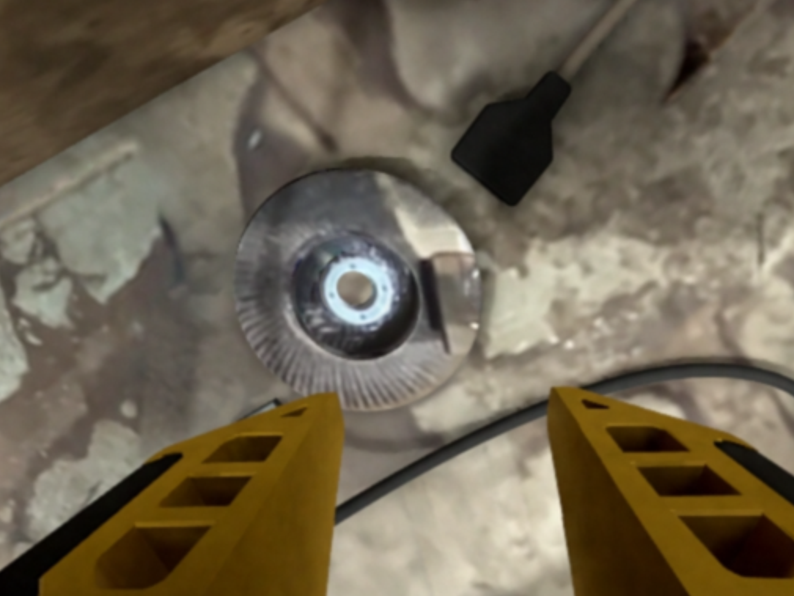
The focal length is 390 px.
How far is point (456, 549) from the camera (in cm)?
21.2
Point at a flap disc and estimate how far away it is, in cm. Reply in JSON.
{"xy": [398, 356], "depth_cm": 17.2}
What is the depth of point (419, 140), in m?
0.166
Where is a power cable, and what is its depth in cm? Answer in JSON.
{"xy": [502, 167], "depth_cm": 15.4}
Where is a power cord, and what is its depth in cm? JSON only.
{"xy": [681, 370], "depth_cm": 17.8}
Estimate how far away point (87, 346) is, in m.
0.192
